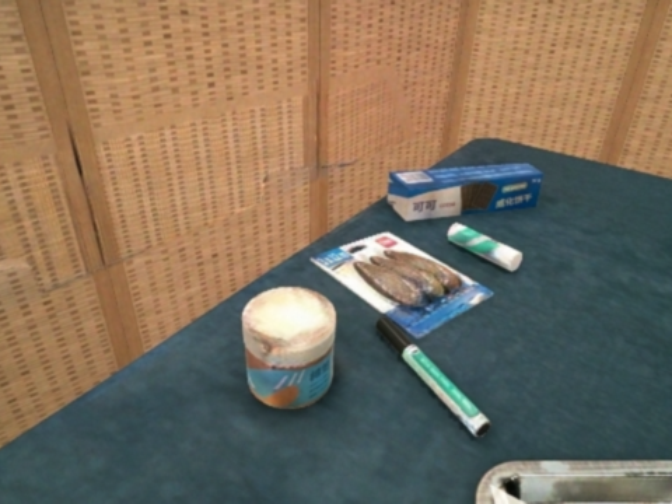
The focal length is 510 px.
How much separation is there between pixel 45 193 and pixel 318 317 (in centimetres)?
64.1

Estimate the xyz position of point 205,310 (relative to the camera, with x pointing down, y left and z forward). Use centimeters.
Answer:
(13.1, 29.3, 114.1)

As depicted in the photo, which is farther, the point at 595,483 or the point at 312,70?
the point at 312,70

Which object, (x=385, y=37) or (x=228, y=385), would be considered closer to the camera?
(x=228, y=385)

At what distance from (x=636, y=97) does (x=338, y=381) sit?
4.667 ft

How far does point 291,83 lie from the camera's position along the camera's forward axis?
1041 millimetres

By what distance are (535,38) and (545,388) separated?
3.951ft

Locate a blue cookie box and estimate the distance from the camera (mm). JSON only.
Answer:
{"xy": [503, 185], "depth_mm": 716}

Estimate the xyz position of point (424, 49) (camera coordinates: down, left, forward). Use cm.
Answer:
(-50.6, -22.2, 126.7)

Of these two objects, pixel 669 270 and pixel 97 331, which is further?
pixel 97 331

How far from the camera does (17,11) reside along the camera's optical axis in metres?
0.703

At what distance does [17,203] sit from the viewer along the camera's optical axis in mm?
804

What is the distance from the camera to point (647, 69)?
139.4 cm

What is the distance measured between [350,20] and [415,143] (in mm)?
417

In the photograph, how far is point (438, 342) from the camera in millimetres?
485

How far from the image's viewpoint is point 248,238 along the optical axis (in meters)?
1.136

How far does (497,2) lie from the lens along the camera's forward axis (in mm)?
1309

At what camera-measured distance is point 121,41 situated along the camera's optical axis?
0.803 m
